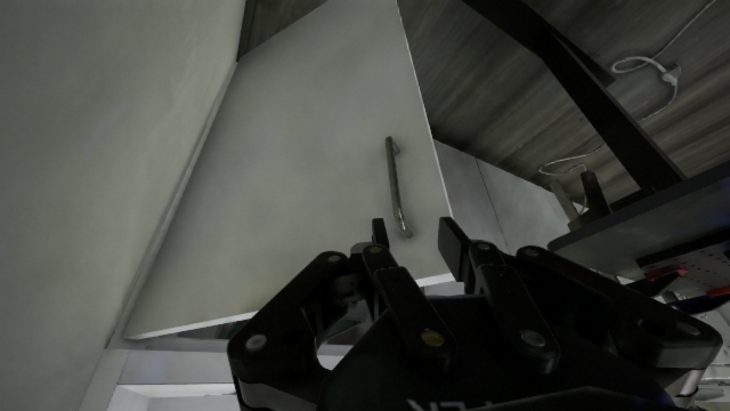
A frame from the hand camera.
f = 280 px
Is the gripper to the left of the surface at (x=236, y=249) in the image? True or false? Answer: false
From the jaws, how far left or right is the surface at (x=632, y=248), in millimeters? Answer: right 317 millimeters
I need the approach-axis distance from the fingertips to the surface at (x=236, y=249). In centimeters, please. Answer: approximately 15.5 centimeters
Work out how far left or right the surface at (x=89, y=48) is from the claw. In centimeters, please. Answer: left 19.6 centimeters
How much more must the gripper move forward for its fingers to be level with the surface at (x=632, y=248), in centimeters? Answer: approximately 15.4 centimeters
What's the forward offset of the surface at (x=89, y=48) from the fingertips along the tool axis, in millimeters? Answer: approximately 40 millimeters
